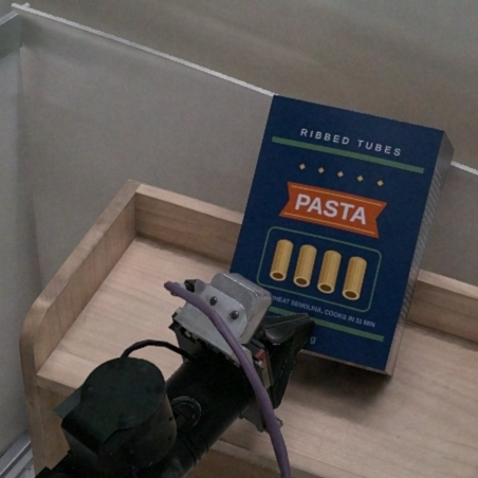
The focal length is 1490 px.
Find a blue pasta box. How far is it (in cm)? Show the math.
Location: (328, 210)
Opposite edges: (306, 353), (366, 113)
Span in the image = √((366 − 306)² + (353 − 113)²) = 247 px
Real span ≈ 19.6 cm
Distance = focal length × real span ÷ span in the image = 1490 × 19.6 ÷ 247 = 118.2 cm
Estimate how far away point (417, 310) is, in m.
1.26
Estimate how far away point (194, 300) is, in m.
0.99
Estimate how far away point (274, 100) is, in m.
1.21
